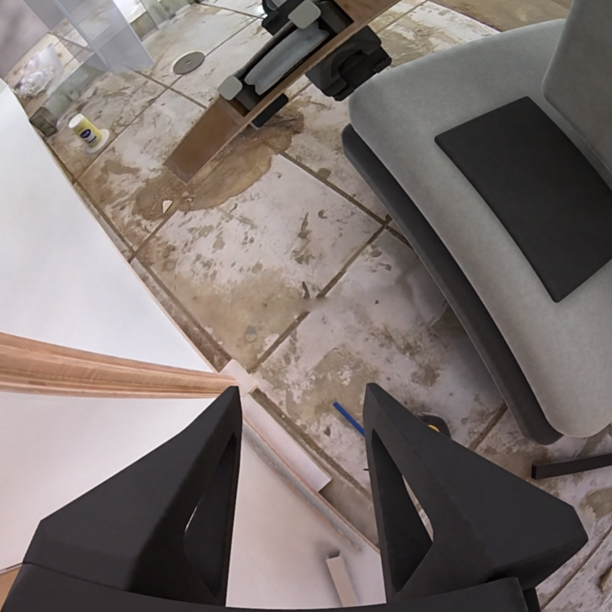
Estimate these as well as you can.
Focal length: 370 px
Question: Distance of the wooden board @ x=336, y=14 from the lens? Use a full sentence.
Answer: The distance from the camera to the wooden board @ x=336, y=14 is 3.2 in.

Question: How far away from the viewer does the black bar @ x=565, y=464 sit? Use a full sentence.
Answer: Looking through the camera, the black bar @ x=565, y=464 is about 15.2 in away.

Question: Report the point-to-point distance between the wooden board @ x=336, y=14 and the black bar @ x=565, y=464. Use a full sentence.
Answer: In the real scene, the wooden board @ x=336, y=14 and the black bar @ x=565, y=464 are separated by 21.8 in, point to point.

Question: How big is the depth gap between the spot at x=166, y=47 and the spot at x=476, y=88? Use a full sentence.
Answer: The camera's distance to the spot at x=166, y=47 is greater than its distance to the spot at x=476, y=88 by 16.2 in.

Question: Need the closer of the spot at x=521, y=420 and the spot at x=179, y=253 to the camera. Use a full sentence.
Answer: Out of the spot at x=521, y=420 and the spot at x=179, y=253, closest to the camera is the spot at x=521, y=420.

